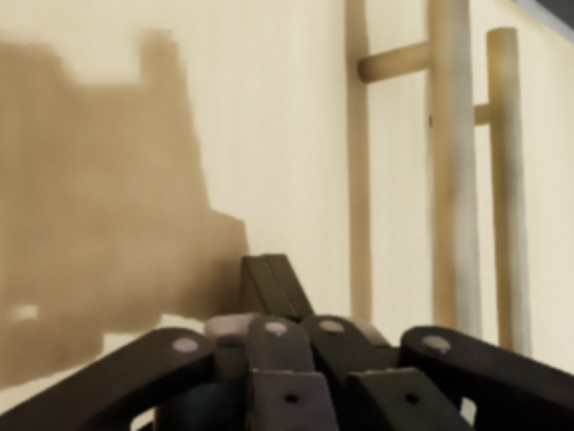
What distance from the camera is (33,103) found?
132 mm

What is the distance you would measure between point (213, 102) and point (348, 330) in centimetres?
7.5

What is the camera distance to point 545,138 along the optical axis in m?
0.416

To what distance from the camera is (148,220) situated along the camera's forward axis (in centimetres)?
15.4

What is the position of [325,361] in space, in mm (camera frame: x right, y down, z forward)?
(6, 26, 118)

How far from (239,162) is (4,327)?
0.079m

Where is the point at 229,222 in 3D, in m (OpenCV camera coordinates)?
(-0.016, 0.002, 0.175)

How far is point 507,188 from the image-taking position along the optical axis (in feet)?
0.913

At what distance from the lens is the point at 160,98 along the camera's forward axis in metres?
0.159

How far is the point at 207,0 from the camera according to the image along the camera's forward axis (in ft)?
0.570

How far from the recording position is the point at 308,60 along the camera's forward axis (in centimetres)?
20.5

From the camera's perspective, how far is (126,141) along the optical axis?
15.0 centimetres

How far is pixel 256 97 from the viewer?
0.612ft

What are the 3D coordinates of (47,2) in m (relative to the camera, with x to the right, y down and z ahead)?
(-0.053, -0.047, 0.136)
